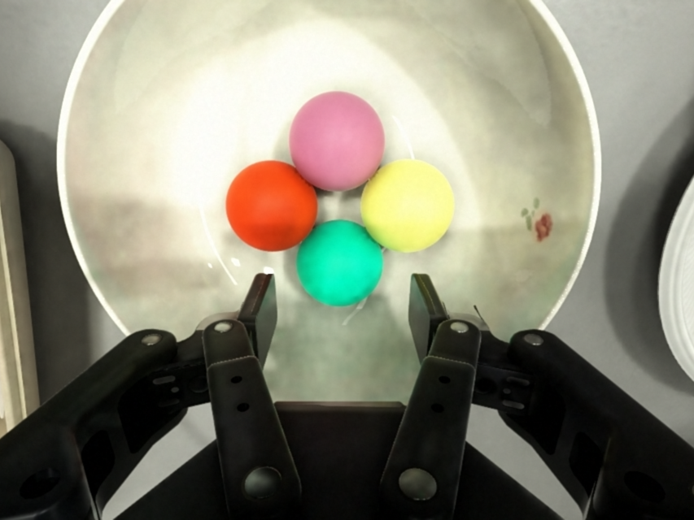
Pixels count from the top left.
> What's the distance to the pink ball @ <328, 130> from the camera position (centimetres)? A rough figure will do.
approximately 15 cm
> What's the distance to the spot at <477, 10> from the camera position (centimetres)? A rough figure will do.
approximately 13 cm
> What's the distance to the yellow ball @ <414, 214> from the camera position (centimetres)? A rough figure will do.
approximately 16 cm
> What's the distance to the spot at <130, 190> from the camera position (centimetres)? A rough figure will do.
approximately 16 cm
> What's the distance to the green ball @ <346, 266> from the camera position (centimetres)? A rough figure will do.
approximately 17 cm
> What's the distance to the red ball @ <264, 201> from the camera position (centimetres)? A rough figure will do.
approximately 16 cm
